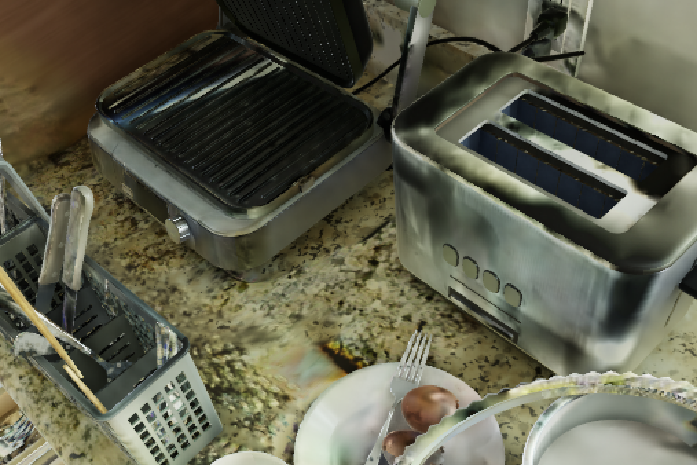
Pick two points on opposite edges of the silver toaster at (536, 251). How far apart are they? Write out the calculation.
Real span ~ 23.7 cm
Edge pixels: (498, 337), (609, 93)
Span in pixels = sqrt((609 - 498)**2 + (337 - 93)**2) = 268 px
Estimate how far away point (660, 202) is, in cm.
55.2
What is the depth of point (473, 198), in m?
0.60
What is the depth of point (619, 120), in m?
0.61
